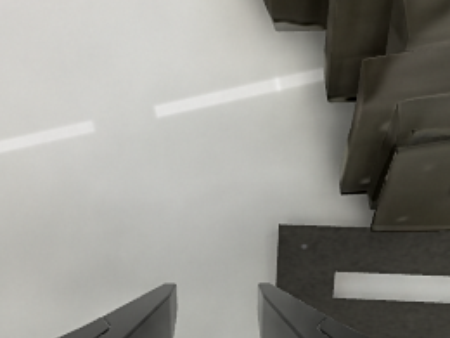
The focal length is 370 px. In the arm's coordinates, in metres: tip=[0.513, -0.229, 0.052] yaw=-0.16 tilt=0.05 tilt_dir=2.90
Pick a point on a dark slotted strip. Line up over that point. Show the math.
Dark slotted strip: pixel (315, 262)
Where the gripper would land: (223, 234)
Gap right in the image ≈ 0.040 m
Gap up in the image ≈ -0.012 m
Image right, in the arm's axes = (cos(yaw), sin(yaw)) = (cos(-0.16), sin(-0.16)) = (0.987, -0.159)
Image up, in the arm's axes = (-sin(yaw), cos(yaw)) = (0.159, 0.987)
Move = gap right × image right + gap up × image up = 0.040 × (0.987, -0.159) + (-0.012) × (0.159, 0.987) = (0.038, -0.018) m
Target = tip + move = (0.513, -0.229) + (0.038, -0.018) = (0.551, -0.247) m
Length of the move = √(0.038² + (-0.018)²) = 0.042 m
Lined up already (within 0.02 m)? 0.042 ≥ 0.02, so no
